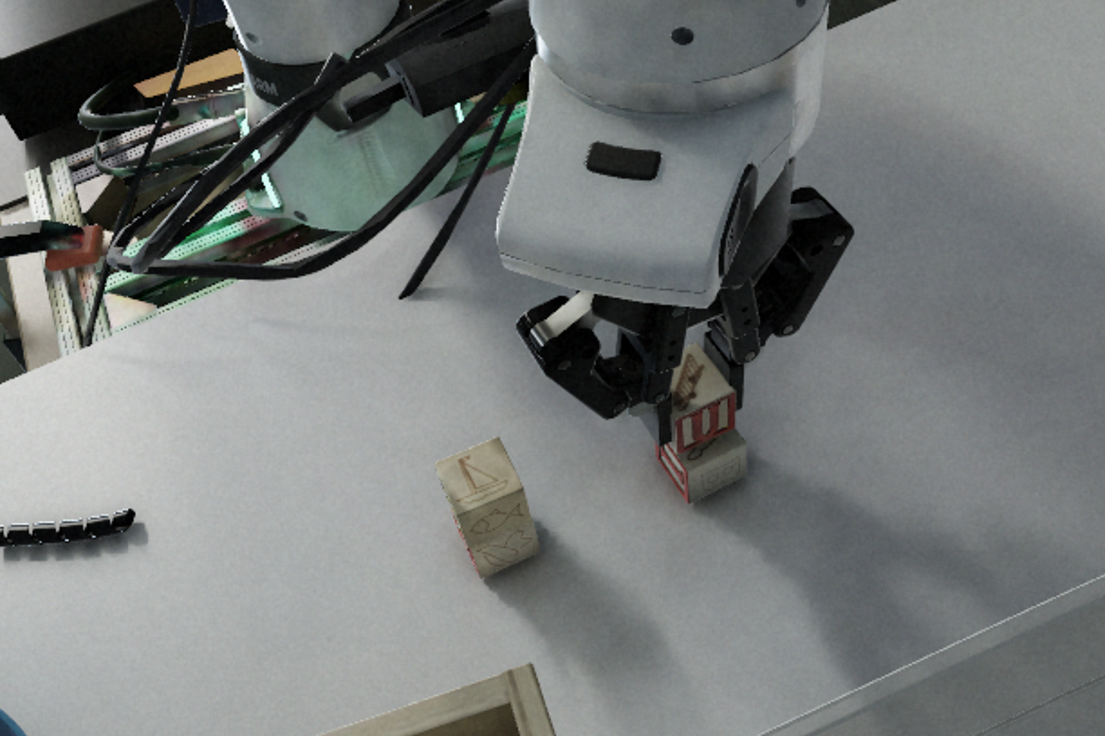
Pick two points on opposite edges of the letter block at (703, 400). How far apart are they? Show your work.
Real size ~ 4.0 cm
Opposite edges: (703, 352), (703, 443)
Size in pixels = 443 - 352 = 91 px
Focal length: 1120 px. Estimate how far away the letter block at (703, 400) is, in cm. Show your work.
Depth = focal length * real size / size in pixels = 1120 * 4.0 / 91 = 49.2 cm
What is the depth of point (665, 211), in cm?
30.7
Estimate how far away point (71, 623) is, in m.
0.54
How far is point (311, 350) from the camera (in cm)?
62.4
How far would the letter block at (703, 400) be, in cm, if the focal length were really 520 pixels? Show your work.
Depth = focal length * real size / size in pixels = 520 * 4.0 / 91 = 22.9 cm
